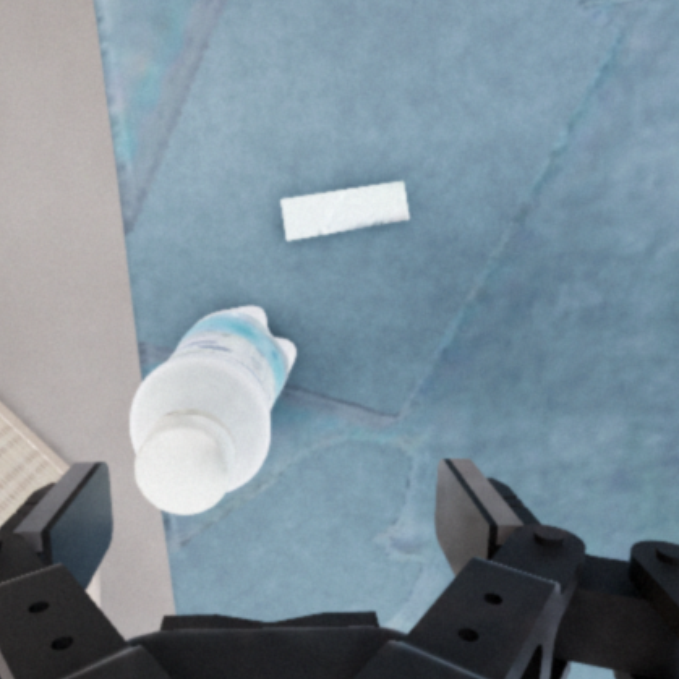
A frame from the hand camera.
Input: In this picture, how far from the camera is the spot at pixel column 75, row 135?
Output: 99.4 centimeters
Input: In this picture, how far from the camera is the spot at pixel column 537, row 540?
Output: 10.5 centimeters
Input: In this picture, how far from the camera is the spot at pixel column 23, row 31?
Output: 95.8 centimeters
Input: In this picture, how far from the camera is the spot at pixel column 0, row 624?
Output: 7.0 centimeters
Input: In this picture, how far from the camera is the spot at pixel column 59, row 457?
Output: 107.2 centimeters
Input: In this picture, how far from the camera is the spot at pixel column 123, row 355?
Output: 107.3 centimeters
